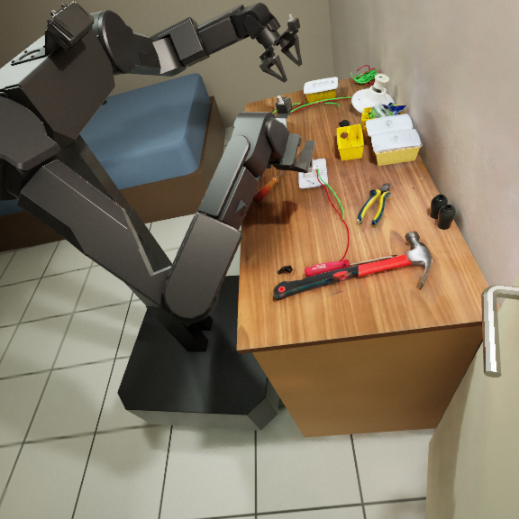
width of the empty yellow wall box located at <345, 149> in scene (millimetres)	82
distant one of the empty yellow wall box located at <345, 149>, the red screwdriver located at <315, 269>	empty yellow wall box
